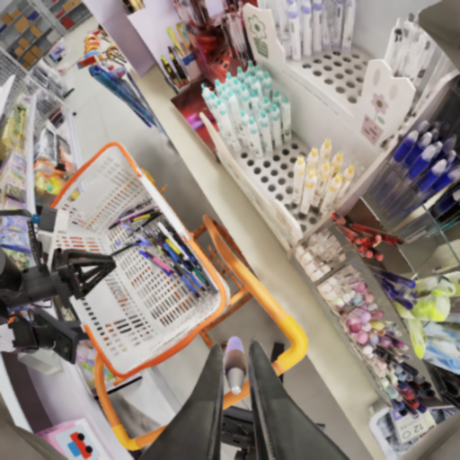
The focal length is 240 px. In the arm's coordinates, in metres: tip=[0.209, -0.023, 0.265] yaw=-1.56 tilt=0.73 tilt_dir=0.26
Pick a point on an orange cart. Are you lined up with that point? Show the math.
Orange cart: pixel (270, 304)
Where the gripper would land if it went straight down: (270, 307)
Error right in the image ≈ 0.000 m
Error up in the image ≈ 0.005 m
Image right, in the arm's axes = (cos(yaw), sin(yaw)) = (cos(-1.56), sin(-1.56)) = (0.011, -1.000)
Image up, in the arm's axes = (-sin(yaw), cos(yaw)) = (1.000, 0.011)
Move = error right × image right + error up × image up = 0.000 × (0.011, -1.000) + 0.005 × (1.000, 0.011) = (0.005, 0.000) m
Goal = tip + move = (0.209, -0.023) + (0.005, 0.000) = (0.214, -0.023) m
Length of the move = √(0.005² + 0.000²) = 0.005 m
Lined up (within 0.02 m)? 0.005 < 0.02, so yes
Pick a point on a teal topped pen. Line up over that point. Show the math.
Teal topped pen: pixel (227, 124)
Where the gripper would land if it went straight down: (270, 307)
Error right in the image ≈ -0.042 m
Error up in the image ≈ 0.261 m
Image right, in the arm's axes = (cos(yaw), sin(yaw)) = (cos(-1.56), sin(-1.56)) = (0.011, -1.000)
Image up, in the arm's axes = (-sin(yaw), cos(yaw)) = (1.000, 0.011)
Move = error right × image right + error up × image up = -0.042 × (0.011, -1.000) + 0.261 × (1.000, 0.011) = (0.261, 0.045) m
Goal = tip + move = (0.209, -0.023) + (0.261, 0.045) = (0.470, 0.022) m
Length of the move = √(0.261² + 0.045²) = 0.265 m
Lined up already (within 0.02 m)? 0.265 ≥ 0.02, so no
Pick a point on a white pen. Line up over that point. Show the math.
White pen: pixel (407, 65)
Where the gripper would land if it went straight down: (270, 307)
Error right in the image ≈ 0.155 m
Error up in the image ≈ 0.199 m
Image right, in the arm's axes = (cos(yaw), sin(yaw)) = (cos(-1.56), sin(-1.56)) = (0.011, -1.000)
Image up, in the arm's axes = (-sin(yaw), cos(yaw)) = (1.000, 0.011)
Move = error right × image right + error up × image up = 0.155 × (0.011, -1.000) + 0.199 × (1.000, 0.011) = (0.201, -0.153) m
Goal = tip + move = (0.209, -0.023) + (0.201, -0.153) = (0.410, -0.176) m
Length of the move = √(0.201² + (-0.153)²) = 0.253 m
Lined up already (within 0.02 m)? 0.253 ≥ 0.02, so no
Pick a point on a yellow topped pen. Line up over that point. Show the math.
Yellow topped pen: pixel (311, 164)
Where the gripper would land if it went straight down: (270, 307)
Error right in the image ≈ 0.063 m
Error up in the image ≈ 0.163 m
Image right, in the arm's axes = (cos(yaw), sin(yaw)) = (cos(-1.56), sin(-1.56)) = (0.011, -1.000)
Image up, in the arm's axes = (-sin(yaw), cos(yaw)) = (1.000, 0.011)
Move = error right × image right + error up × image up = 0.063 × (0.011, -1.000) + 0.163 × (1.000, 0.011) = (0.164, -0.061) m
Goal = tip + move = (0.209, -0.023) + (0.164, -0.061) = (0.373, -0.084) m
Length of the move = √(0.164² + (-0.061)²) = 0.175 m
Lined up already (within 0.02 m)? 0.175 ≥ 0.02, so no
